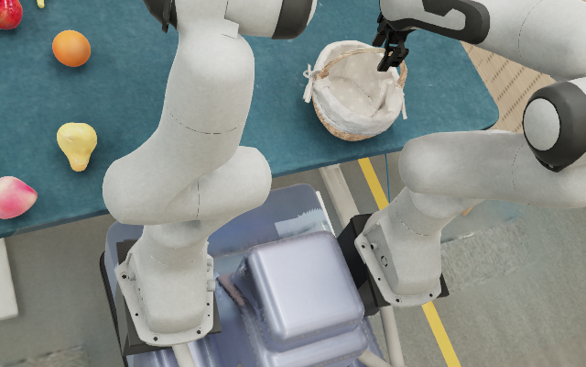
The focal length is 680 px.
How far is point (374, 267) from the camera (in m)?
1.440
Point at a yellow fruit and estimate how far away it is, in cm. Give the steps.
Position in the image: (76, 150)
Endpoints: (68, 123), (88, 158)
Span in the image = √((88 − 68)² + (158 − 123)²) = 40 px
Physical span ≈ 8.0 cm
Distance from the camera = focal length × physical span ÷ span in the image = 680 × 8.0 ÷ 40 = 136.0 cm
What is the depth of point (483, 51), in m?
2.251
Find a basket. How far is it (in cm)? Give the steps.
Position in the image: (363, 113)
Endpoints: (354, 40), (354, 141)
Span in the image = 141 − 40 = 101 px
Physical span ≈ 23.6 cm
Distance from the camera = focal length × physical span ÷ span in the image = 680 × 23.6 ÷ 101 = 158.9 cm
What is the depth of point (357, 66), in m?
1.643
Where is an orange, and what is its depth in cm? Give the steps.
Position in the image: (76, 44)
Endpoints: (59, 60), (84, 35)
Span in the image = √((84 − 59)² + (60 − 35)²) = 35 px
Physical span ≈ 7.4 cm
Distance from the camera = focal length × physical span ÷ span in the image = 680 × 7.4 ÷ 35 = 143.8 cm
